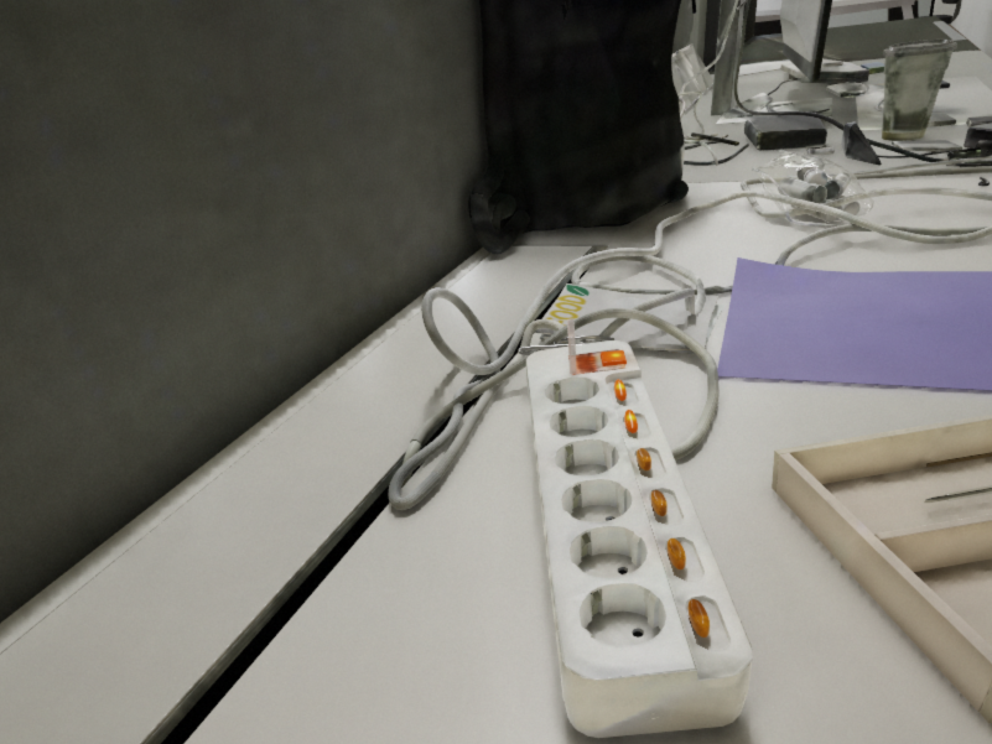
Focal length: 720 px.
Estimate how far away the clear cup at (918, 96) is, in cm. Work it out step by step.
True span ≈ 15.5 cm
Endpoints: (918, 138), (920, 41)
Apparent span = √((920 - 918)² + (138 - 41)²) = 97 px
Depth = focal length × true span / apparent span = 720 × 15.5 / 97 = 115.1 cm
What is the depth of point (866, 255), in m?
0.78
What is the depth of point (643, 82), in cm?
92.0
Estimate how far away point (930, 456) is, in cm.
44.6
